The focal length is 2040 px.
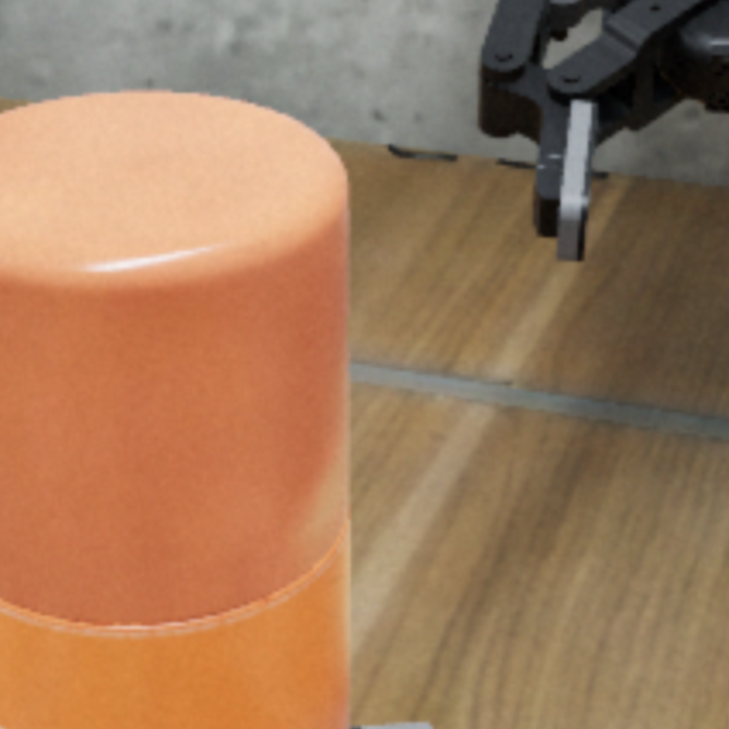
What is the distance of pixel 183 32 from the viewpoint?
3.288 ft

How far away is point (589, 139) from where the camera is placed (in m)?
0.511

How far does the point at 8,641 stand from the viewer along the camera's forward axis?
4.97 inches

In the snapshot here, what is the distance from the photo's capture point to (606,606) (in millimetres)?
644

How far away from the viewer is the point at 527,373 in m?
0.782

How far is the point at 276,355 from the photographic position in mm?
118

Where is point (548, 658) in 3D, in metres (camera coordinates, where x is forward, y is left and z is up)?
(0.619, -0.055, -0.088)

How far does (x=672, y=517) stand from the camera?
2.269 feet

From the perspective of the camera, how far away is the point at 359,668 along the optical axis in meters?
0.612

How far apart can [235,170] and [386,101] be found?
86.9 centimetres

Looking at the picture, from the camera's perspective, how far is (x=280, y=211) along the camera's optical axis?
0.385 feet

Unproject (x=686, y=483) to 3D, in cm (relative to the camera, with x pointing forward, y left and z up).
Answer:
(71.2, -11.0, -4.1)

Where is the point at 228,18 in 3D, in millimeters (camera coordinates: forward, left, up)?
(991, 66, 169)
